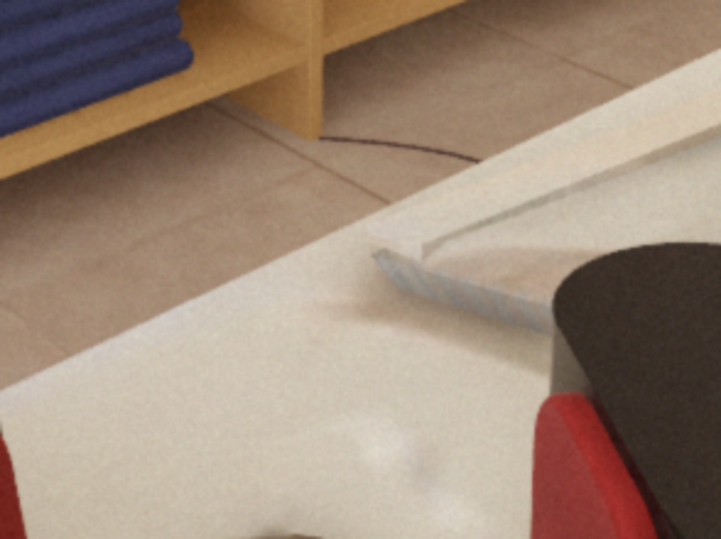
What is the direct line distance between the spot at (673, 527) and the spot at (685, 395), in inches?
0.7 in
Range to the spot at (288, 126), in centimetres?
188.4 cm
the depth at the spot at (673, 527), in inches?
3.9 in
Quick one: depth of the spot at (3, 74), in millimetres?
1557 mm
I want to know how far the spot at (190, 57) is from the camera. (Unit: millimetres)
1713 mm
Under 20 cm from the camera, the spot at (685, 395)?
Yes
